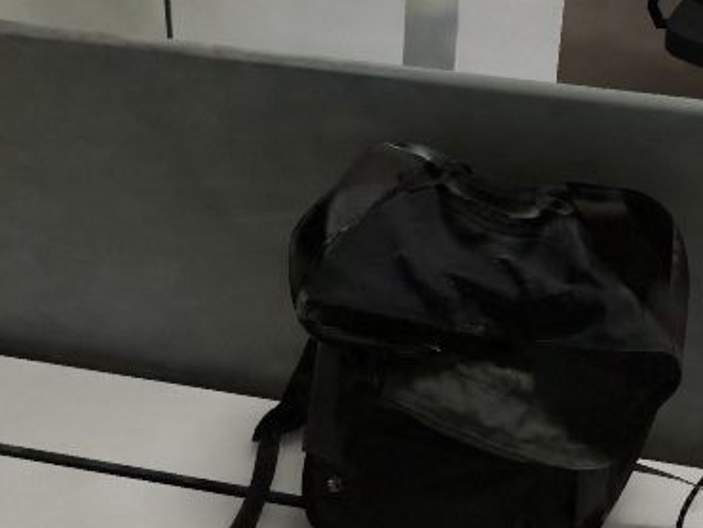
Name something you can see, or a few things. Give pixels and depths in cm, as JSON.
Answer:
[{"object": "black backpack", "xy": [468, 439], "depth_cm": 127.6}]

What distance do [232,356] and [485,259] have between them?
0.463 metres

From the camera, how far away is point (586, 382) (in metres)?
1.298

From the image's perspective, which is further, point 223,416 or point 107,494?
point 223,416

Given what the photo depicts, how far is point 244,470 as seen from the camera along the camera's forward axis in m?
1.526

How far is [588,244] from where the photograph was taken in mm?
1302

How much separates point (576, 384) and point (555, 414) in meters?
0.041

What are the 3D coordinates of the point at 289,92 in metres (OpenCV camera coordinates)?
(-0.063, -0.175, 1.467)

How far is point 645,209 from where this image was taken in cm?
131.8

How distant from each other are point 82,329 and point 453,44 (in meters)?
0.547

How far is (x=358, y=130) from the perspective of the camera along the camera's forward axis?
1470 millimetres

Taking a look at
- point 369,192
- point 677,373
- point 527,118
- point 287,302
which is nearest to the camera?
point 677,373

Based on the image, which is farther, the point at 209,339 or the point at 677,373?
the point at 209,339

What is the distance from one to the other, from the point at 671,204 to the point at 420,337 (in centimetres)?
32.1

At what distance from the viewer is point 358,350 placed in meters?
1.332

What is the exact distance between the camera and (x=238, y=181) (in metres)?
1.536

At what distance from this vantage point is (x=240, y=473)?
152.0cm

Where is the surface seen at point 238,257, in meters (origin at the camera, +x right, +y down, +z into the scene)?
(-0.125, -0.007, 1.587)
